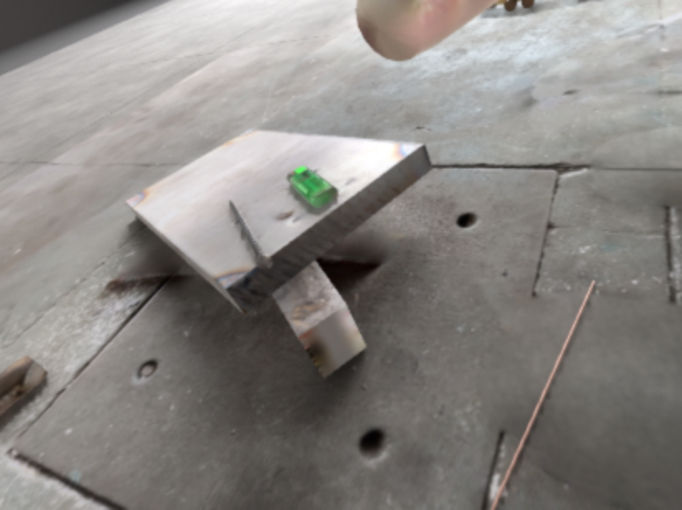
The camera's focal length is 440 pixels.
Input: Estimate the actual length of the small support block. [mm]
Output: About 74 mm.
Input: Who is nearer to the camera, the small support block or the wooden mallet?
Output: The small support block.
Input: Teleop here, how wide is the small support block so I can set the jaws? [mm]
Output: About 38 mm.
